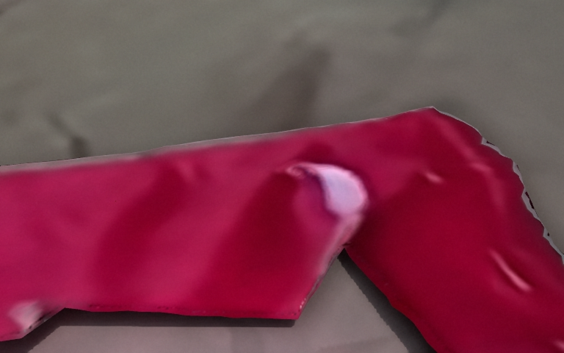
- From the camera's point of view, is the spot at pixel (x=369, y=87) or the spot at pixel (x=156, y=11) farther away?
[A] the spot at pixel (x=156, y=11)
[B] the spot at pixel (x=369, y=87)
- [A] the spot at pixel (x=156, y=11)
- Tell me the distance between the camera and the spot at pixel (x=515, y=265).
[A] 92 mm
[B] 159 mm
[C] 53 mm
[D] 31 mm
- [B] 159 mm
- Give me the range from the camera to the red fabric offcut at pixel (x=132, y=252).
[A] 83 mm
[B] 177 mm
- [B] 177 mm
